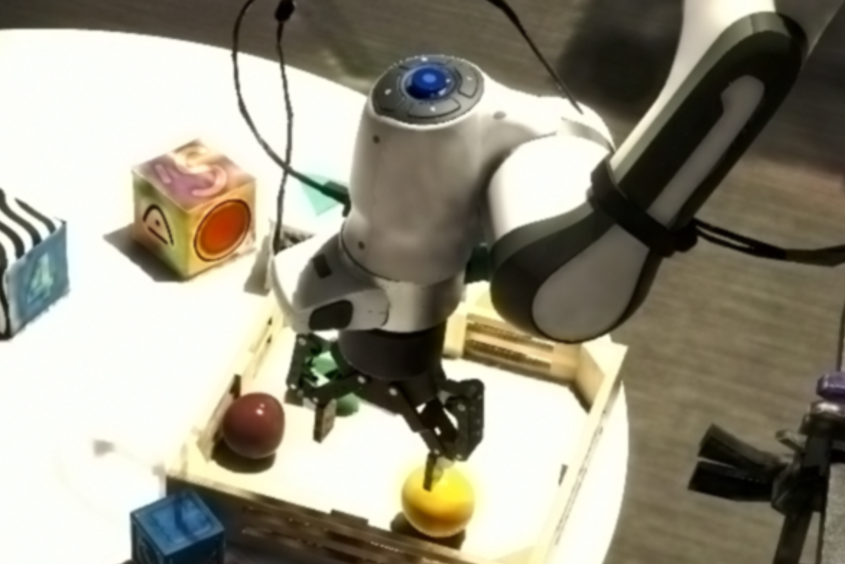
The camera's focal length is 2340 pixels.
teleop here, will the dark red round fruit at [252, 433] fit between the pads at 10 cm open? Reply YES or NO.

YES

